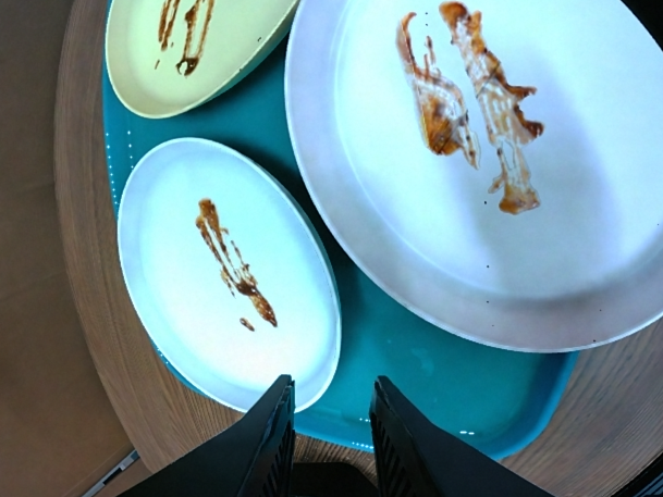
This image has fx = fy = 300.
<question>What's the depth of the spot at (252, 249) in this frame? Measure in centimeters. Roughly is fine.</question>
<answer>16 centimeters</answer>
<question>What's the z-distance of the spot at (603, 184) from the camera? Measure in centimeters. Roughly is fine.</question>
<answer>7 centimeters</answer>
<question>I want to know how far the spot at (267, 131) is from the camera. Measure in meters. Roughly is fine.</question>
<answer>0.14 meters</answer>
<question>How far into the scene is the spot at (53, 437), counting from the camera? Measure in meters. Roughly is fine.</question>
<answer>0.35 meters</answer>
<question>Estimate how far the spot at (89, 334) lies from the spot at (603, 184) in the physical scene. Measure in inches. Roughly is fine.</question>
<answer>24 inches</answer>
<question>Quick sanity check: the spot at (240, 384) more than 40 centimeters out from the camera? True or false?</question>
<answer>false</answer>
